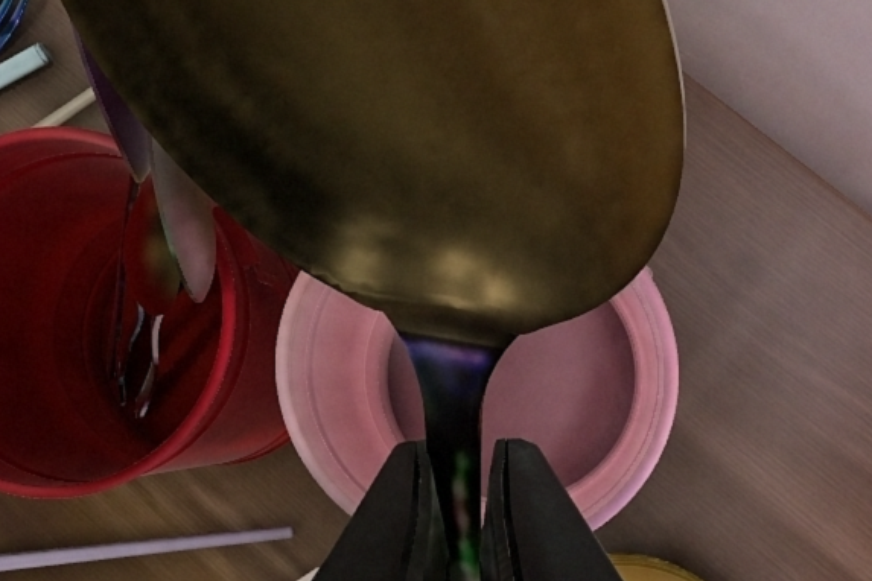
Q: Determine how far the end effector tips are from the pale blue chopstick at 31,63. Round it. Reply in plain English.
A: Straight-line range from the fingertips to the pale blue chopstick at 31,63: 31 cm.
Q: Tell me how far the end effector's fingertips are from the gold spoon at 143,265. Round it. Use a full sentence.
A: The Euclidean distance from the gripper fingertips to the gold spoon at 143,265 is 14 cm.
